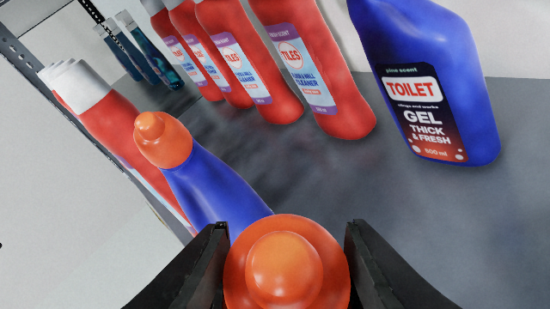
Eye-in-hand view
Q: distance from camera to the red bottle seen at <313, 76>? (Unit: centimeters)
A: 42.9 centimeters.
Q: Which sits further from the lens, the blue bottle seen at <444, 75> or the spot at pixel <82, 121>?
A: The spot at pixel <82, 121>.
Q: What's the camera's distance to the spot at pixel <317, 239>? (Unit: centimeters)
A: 8.0 centimeters.
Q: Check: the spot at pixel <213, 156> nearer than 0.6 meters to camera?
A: Yes.
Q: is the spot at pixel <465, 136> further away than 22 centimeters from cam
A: Yes.
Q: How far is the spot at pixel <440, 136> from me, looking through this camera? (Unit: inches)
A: 13.4 inches.
